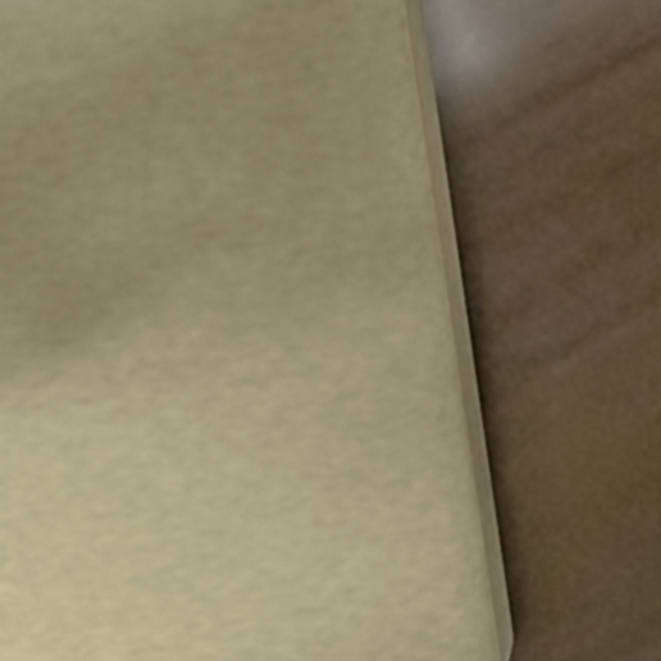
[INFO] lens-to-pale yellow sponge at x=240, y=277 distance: 221mm
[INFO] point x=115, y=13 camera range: 214mm
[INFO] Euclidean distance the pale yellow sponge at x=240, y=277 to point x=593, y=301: 49mm
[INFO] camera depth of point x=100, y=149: 217mm
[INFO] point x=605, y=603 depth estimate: 252mm
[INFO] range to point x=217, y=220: 219mm
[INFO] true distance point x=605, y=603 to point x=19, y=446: 82mm
